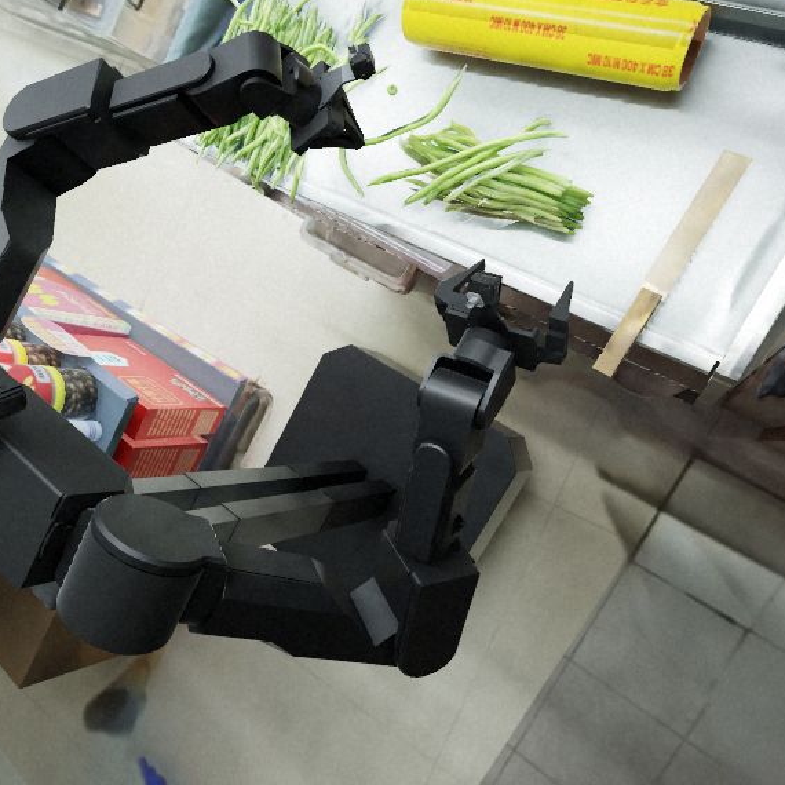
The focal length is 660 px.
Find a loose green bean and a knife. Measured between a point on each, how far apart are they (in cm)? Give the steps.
Loose green bean: pixel (437, 108), depth ≈ 83.3 cm
Knife: pixel (703, 207), depth ≈ 77.2 cm
Gap across the image ≈ 33.4 cm
Depth gap = 83.3 - 77.2 = 6.1 cm
Straight-line distance = sqrt(gap across the image^2 + depth gap^2) = sqrt(33.4^2 + 6.1^2) = 34.0 cm
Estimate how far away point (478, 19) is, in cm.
83.2
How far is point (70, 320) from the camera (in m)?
2.083
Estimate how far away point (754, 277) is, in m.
0.746
